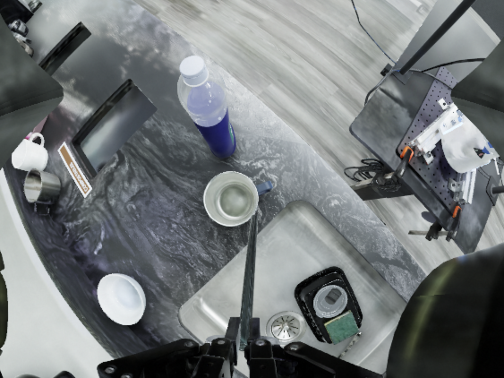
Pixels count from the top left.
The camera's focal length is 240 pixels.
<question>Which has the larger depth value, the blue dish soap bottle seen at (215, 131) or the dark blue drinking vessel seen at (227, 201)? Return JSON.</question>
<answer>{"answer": "dark blue drinking vessel"}</answer>
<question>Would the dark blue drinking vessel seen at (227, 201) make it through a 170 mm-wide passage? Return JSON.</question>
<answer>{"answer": true}</answer>
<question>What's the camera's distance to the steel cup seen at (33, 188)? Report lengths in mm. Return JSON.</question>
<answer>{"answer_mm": 432}</answer>
